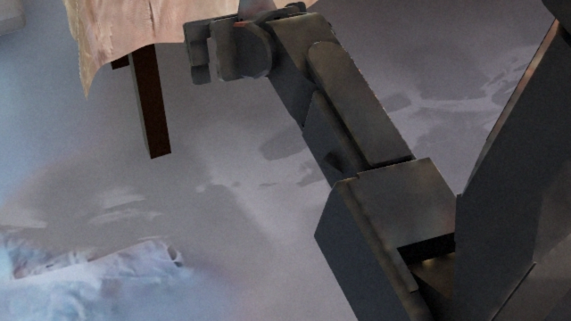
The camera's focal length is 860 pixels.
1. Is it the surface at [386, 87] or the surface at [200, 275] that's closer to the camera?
The surface at [200, 275].
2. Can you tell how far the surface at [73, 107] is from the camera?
Around 1.71 m.
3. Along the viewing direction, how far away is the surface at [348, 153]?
Around 0.74 m.
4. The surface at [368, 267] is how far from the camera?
Around 0.68 m.
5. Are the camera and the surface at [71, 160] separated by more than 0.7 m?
Yes.
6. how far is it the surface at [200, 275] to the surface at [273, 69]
Around 0.68 m.
